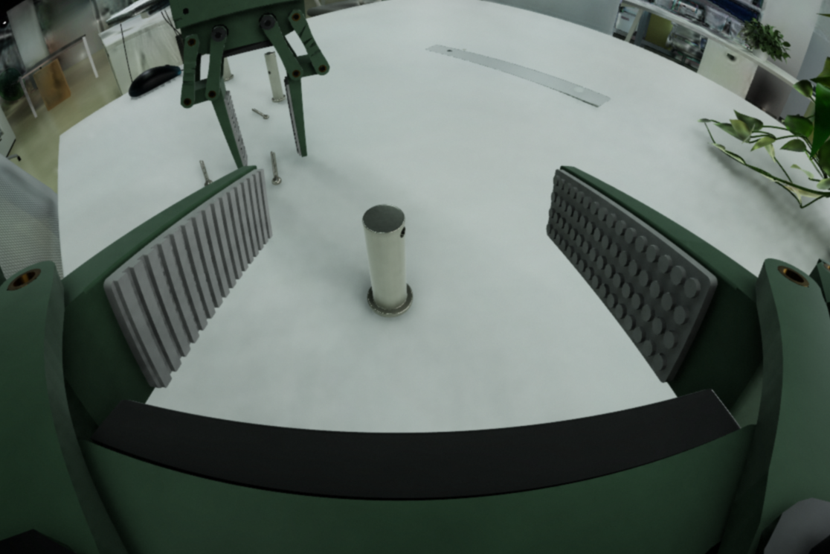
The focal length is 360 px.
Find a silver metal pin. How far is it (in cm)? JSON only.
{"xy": [388, 246], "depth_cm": 16.3}
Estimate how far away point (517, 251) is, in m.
0.236
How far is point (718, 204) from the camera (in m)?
0.277
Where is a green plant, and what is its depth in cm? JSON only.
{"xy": [744, 130], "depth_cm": 28.9}
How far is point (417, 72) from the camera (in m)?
0.449
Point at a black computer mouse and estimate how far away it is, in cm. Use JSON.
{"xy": [139, 88], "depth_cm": 48.0}
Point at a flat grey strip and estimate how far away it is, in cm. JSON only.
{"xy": [599, 100], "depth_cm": 41.1}
